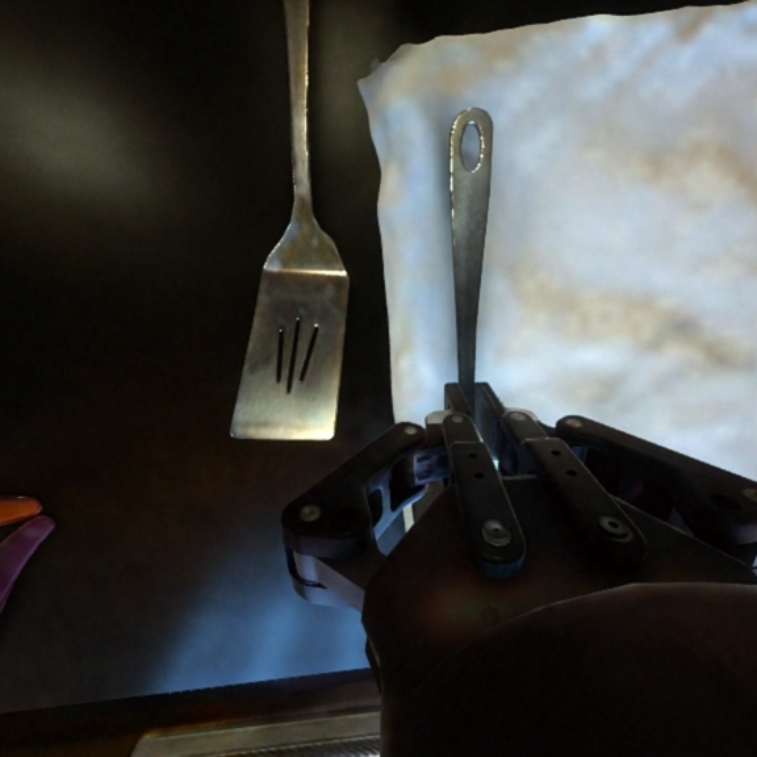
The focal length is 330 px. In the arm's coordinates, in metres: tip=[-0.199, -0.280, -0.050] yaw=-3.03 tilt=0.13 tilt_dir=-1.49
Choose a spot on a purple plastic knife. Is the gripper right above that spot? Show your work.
Purple plastic knife: at (11, 561)
Where the gripper would land: (458, 387)
Error right in the image ≈ -0.324 m
Error up in the image ≈ -0.126 m
Image right, in the arm's axes = (cos(yaw), sin(yaw)) = (cos(-3.03), sin(-3.03)) = (-0.994, -0.111)
Image up, in the arm's axes = (-sin(yaw), cos(yaw)) = (0.111, -0.994)
Move = error right × image right + error up × image up = -0.324 × (-0.994, -0.111) + (-0.126) × (0.111, -0.994) = (0.308, 0.161) m
New position = tip + move = (-0.199, -0.280) + (0.308, 0.161) = (0.109, -0.119) m
Length of the move = √(0.308² + 0.161²) = 0.348 m
Lined up (within 0.02 m)? 0.348 ≥ 0.02, so no
